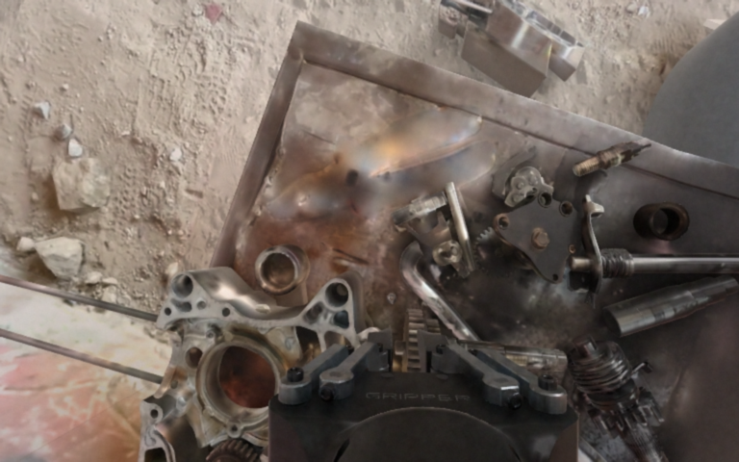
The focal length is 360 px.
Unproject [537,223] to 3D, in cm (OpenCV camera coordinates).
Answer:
(13.0, -0.6, 27.6)

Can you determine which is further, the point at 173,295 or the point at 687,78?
the point at 687,78

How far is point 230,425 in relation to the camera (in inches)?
11.28

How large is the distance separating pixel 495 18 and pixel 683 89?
0.320m

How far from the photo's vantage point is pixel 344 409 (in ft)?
0.346

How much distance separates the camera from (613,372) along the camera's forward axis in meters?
0.256

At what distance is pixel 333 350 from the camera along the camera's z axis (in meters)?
0.137

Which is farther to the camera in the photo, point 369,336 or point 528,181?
point 528,181

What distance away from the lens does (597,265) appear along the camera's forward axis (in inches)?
10.47

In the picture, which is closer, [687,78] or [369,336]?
[369,336]

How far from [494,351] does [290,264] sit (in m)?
0.211

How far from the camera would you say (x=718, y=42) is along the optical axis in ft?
1.748

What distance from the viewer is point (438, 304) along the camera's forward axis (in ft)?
0.961

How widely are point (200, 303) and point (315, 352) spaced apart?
0.102 m

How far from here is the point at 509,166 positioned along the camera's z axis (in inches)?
11.73

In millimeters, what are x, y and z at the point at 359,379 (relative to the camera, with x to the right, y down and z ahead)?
(-4, 53, 126)

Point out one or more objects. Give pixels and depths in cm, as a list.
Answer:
- silver crankcase (246,319): 26.5 cm
- spark plug (625,151): 27.6 cm
- boxy metal assembly (537,41): 61.0 cm
- stepped metal cylinder (654,313): 26.8 cm
- dark oil pump plate (533,230): 27.4 cm

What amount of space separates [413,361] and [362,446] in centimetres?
18.7
